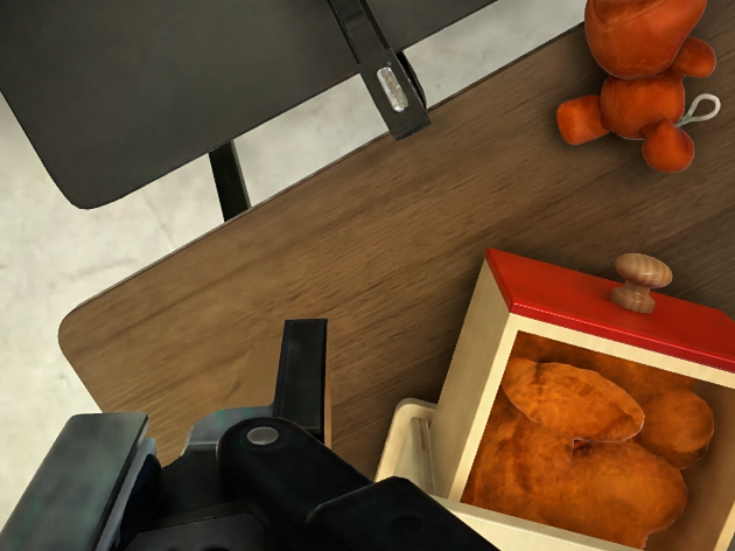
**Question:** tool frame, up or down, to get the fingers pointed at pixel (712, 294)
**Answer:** down

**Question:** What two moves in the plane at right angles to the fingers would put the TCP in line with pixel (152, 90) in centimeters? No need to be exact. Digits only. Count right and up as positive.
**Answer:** (-12, 0)

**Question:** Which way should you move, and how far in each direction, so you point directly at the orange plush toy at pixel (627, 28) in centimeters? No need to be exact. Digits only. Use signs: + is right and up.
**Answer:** (8, 3)

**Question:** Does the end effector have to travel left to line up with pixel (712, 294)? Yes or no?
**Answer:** No

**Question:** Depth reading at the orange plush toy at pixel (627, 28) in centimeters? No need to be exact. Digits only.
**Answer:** 37

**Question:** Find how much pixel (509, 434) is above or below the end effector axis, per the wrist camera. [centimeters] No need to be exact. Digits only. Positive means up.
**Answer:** -13

